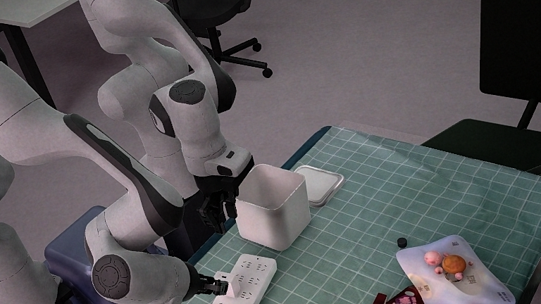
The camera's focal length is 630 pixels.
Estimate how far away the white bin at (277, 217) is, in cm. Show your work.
Real size ≈ 18.9 cm
Opposite edges: (262, 244), (284, 169)
Size in pixels = sqrt((284 - 262)^2 + (244 - 169)^2) = 78 px
Depth = focal length * real size / size in pixels = 630 * 18.9 / 78 = 152.7 cm
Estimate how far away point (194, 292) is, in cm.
116.0
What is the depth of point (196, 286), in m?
1.160
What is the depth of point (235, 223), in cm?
160.9
